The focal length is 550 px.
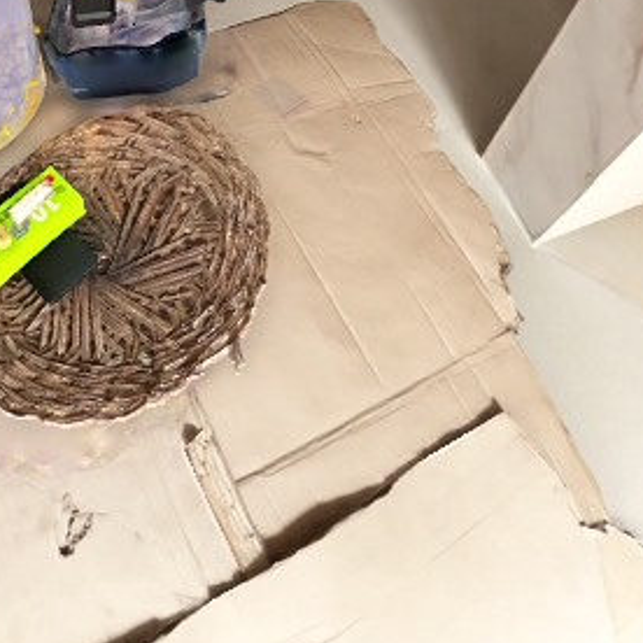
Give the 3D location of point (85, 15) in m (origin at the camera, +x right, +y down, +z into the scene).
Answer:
(-0.309, -0.398, 0.587)

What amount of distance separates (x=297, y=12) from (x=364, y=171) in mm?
340

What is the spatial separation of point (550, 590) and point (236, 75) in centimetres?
81.5

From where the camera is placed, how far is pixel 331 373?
620 millimetres

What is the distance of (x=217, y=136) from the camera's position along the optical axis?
65.3 centimetres

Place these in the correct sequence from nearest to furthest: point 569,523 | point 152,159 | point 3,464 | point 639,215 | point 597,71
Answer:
point 597,71 < point 3,464 < point 569,523 < point 152,159 < point 639,215

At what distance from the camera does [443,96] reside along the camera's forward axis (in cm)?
79.0

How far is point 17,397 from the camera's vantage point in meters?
0.513

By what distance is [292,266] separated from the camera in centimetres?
65.8

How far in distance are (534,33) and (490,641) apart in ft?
3.309

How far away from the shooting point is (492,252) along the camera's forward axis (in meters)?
0.701

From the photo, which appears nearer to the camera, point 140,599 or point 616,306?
point 140,599

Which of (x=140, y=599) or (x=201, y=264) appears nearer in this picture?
(x=140, y=599)

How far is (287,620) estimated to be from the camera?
513 mm

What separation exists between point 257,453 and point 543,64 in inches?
21.88

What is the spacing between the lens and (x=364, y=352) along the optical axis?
633 mm

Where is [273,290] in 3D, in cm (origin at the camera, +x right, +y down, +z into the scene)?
(-5.7, -3.7, 64.5)
